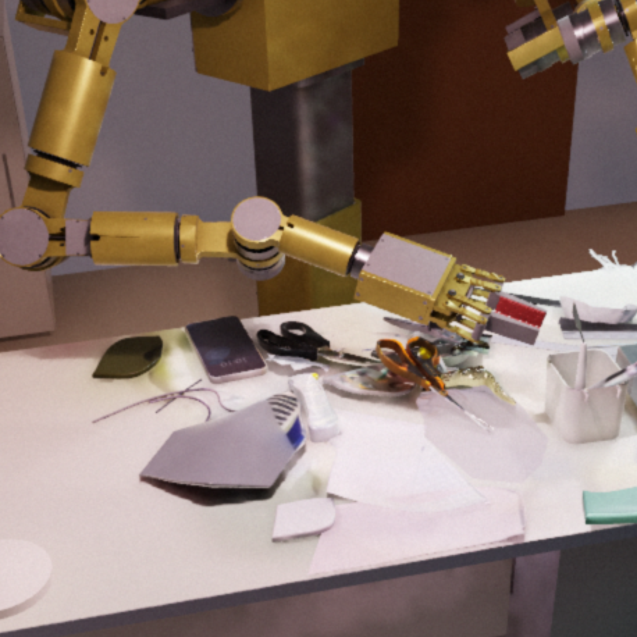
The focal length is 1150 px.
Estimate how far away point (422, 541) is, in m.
1.26
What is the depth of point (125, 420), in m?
1.49
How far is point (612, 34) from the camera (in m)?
1.53
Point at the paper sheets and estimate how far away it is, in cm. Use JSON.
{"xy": [384, 470], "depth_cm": 137.2}
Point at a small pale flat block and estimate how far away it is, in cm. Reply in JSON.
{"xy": [298, 513], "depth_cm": 129.5}
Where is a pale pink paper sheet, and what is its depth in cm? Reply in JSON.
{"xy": [391, 534], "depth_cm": 127.0}
